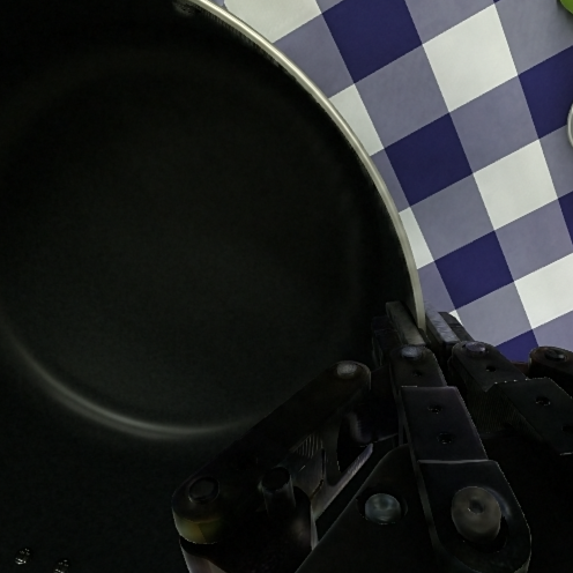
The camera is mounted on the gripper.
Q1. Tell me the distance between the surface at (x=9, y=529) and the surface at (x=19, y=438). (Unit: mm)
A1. 50 mm.

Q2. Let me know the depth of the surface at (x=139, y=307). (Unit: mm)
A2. 262 mm.

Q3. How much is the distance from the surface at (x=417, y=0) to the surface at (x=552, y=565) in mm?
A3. 269 mm.

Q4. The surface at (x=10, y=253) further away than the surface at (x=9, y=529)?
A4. Yep.

